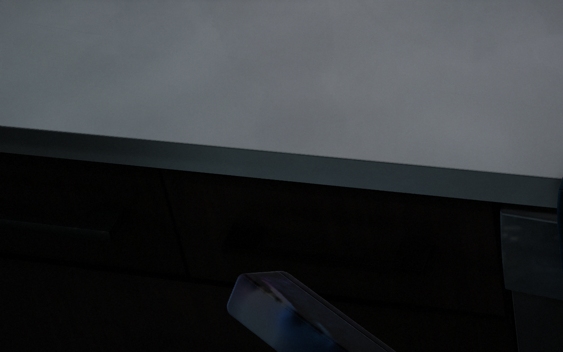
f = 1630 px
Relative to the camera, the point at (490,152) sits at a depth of 157 cm.
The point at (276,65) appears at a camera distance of 175 cm.
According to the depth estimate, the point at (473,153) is 157 cm from the camera.
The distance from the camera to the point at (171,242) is 179 cm.
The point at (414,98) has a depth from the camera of 166 cm.
